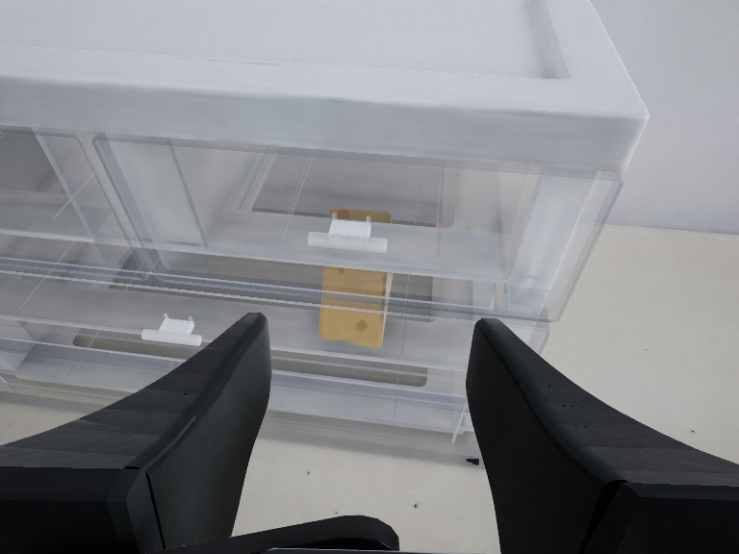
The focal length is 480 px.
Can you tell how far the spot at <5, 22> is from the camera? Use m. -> It's roughly 0.184 meters from the lens.
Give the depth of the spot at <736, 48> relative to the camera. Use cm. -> That's 34.0 centimeters.
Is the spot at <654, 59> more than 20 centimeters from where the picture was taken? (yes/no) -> yes
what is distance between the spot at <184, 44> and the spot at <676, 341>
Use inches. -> I get 15.0 inches.
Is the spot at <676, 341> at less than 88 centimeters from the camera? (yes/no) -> yes
